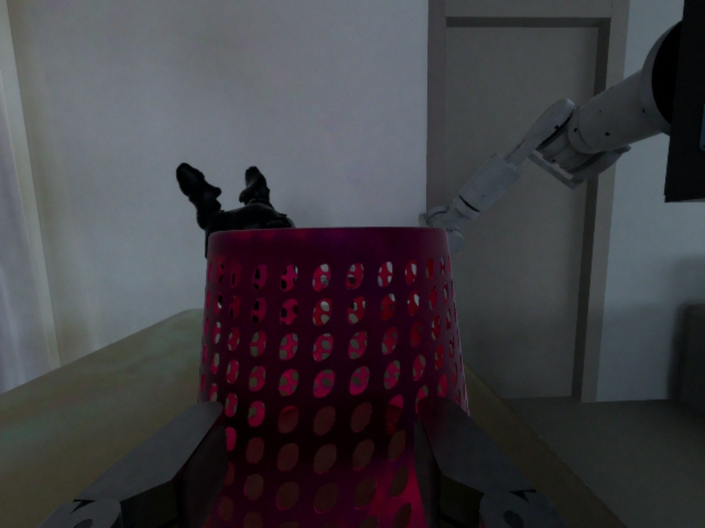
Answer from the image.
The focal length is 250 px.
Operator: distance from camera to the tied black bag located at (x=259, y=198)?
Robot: 650 mm.
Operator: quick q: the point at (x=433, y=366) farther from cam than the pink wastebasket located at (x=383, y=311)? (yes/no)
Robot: No.
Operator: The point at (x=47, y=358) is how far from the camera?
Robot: 1066 mm.
